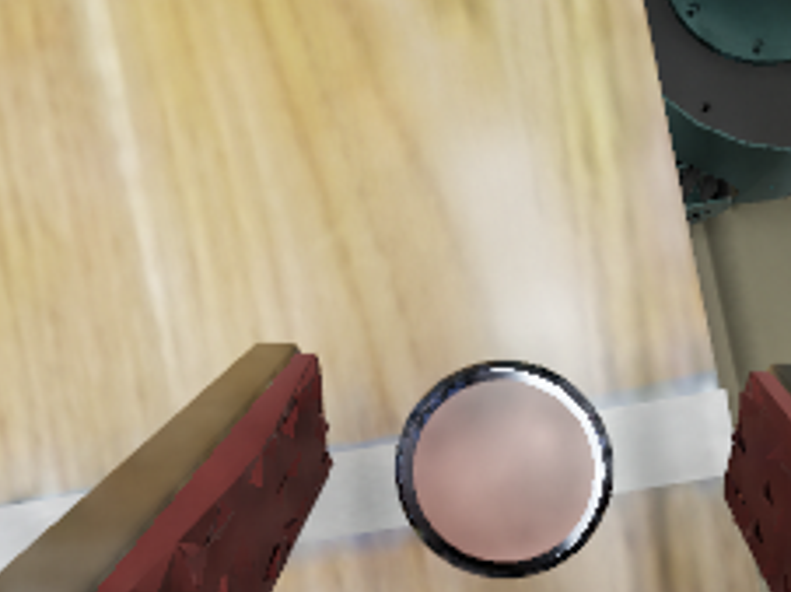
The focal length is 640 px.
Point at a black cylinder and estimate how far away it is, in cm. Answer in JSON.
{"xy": [509, 478], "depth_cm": 5.4}
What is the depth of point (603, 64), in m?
0.131
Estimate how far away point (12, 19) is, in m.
0.134
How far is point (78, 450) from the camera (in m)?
0.134
